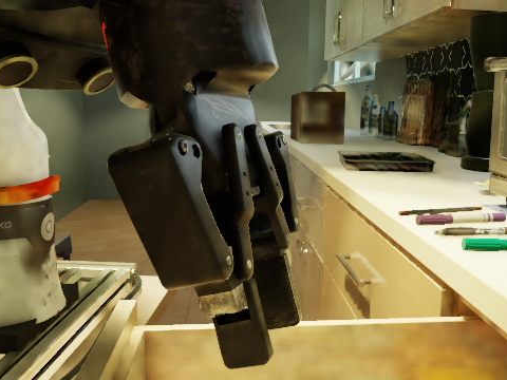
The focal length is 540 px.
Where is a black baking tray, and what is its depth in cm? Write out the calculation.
Position in the image: (360, 156)
Edge pixels: (340, 160), (435, 162)
Span in pixels = sqrt((435 - 340)^2 + (162 - 160)^2) = 95 px
Physical span: about 26.8 cm
Distance from the camera = focal length * physical span / span in pixels = 540 * 26.8 / 95 = 152.3 cm
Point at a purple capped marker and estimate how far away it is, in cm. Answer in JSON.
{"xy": [435, 221], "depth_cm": 77.8}
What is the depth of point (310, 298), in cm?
166.4
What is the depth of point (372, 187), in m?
1.13
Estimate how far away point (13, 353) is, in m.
0.59
